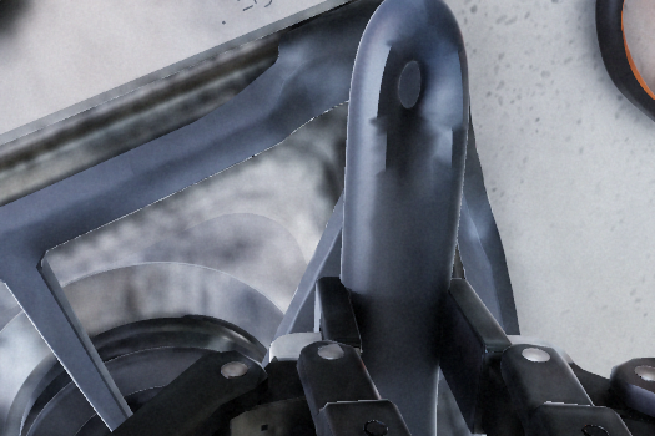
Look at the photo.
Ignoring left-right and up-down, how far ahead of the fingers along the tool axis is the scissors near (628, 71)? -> 0.10 metres
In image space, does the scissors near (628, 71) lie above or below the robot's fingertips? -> above
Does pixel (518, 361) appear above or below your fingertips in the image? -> below
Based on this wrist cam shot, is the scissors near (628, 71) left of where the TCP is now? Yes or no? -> no
